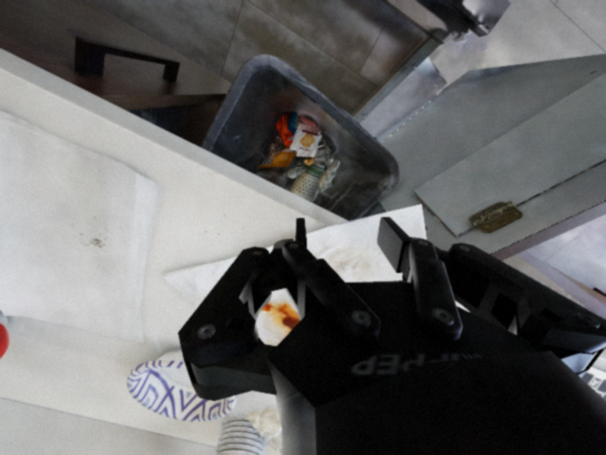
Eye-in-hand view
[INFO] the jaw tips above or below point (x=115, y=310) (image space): above
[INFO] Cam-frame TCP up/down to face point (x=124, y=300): down
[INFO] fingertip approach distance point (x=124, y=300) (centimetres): 7.9
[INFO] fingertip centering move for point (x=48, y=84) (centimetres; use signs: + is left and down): +23.3, -9.7
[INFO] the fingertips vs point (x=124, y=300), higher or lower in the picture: higher
